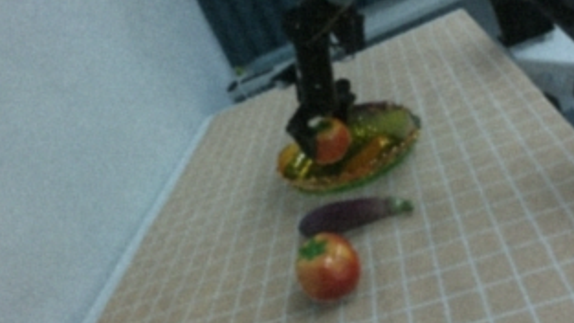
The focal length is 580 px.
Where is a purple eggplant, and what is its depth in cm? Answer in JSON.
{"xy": [325, 217], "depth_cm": 80.9}
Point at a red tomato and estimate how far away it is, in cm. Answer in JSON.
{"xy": [331, 263], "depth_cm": 66.6}
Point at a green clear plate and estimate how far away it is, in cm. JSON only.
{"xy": [316, 193], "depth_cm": 91.4}
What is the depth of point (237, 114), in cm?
164.4
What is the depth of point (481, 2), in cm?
231.0
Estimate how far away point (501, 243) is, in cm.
65.4
